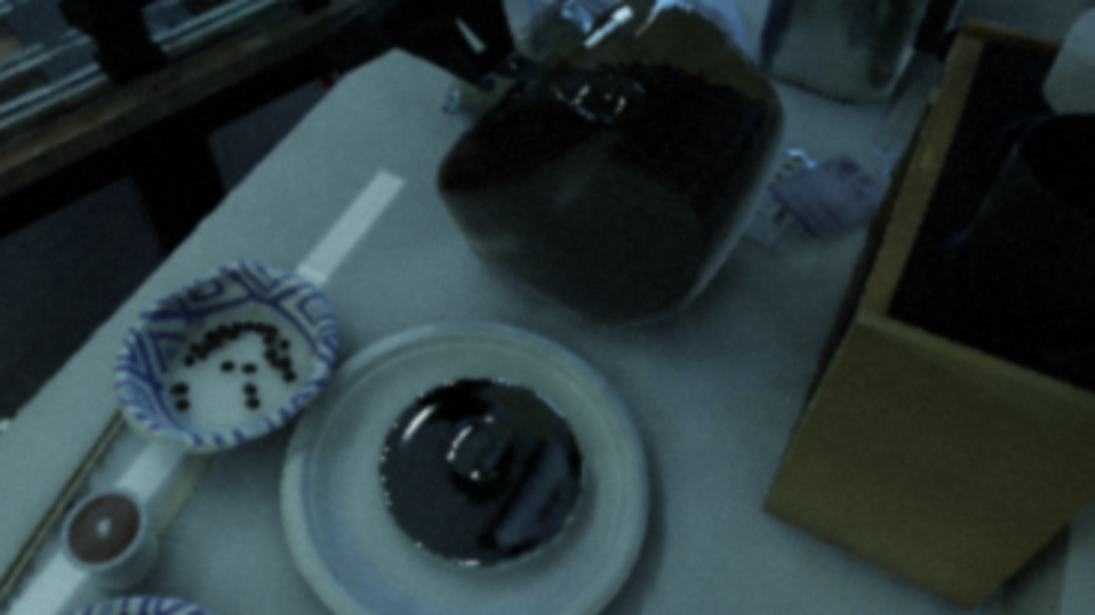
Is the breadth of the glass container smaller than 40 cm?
Yes.

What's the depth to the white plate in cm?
52.3

